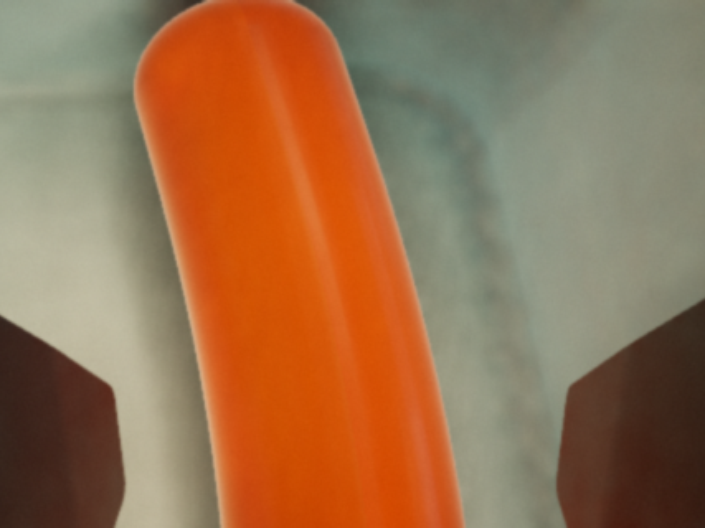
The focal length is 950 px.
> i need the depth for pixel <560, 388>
Roughly 4.8 inches.
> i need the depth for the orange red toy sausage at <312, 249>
Roughly 4.0 inches.
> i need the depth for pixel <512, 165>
Roughly 5.1 inches.
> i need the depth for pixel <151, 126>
Roughly 4.4 inches.
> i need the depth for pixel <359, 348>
Roughly 3.9 inches.
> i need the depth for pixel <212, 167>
Roughly 4.1 inches.
